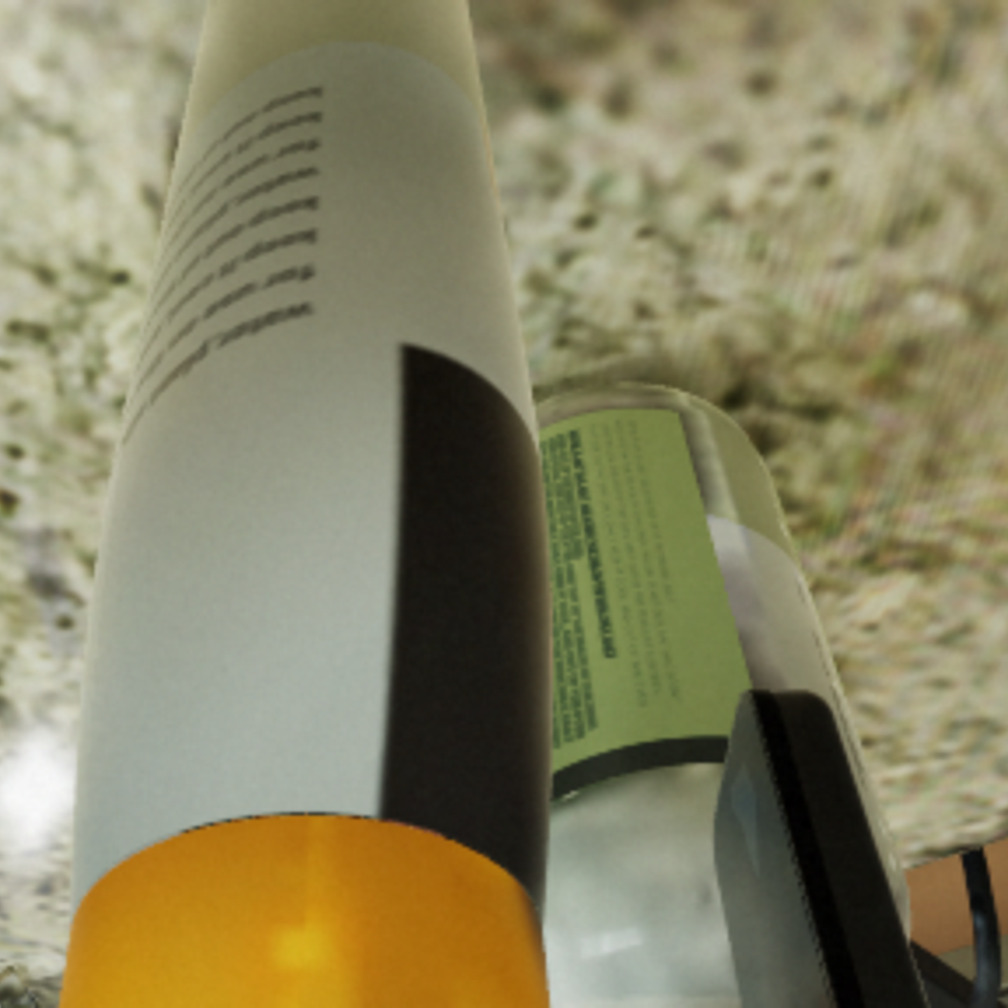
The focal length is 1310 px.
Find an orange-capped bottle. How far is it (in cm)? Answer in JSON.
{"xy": [379, 589], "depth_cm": 9.4}
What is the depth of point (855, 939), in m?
0.08
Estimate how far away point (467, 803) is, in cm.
8.8
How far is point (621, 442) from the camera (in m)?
0.25
